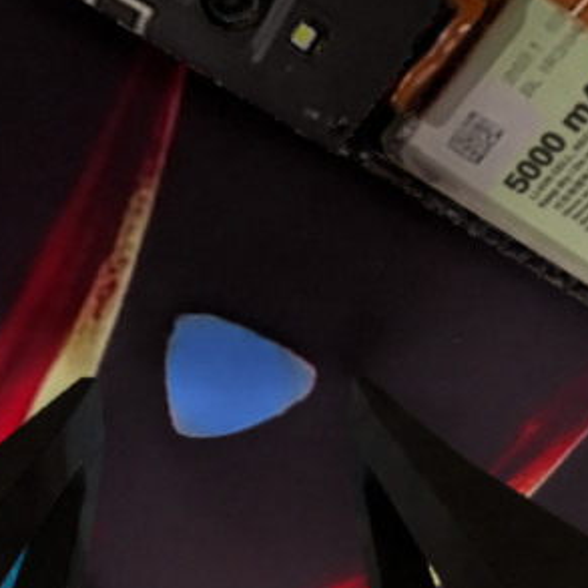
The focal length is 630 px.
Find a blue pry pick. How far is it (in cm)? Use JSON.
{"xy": [247, 366], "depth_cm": 11.9}
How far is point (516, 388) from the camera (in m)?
0.12
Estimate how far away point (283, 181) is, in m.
0.10
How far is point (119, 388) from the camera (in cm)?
12.5
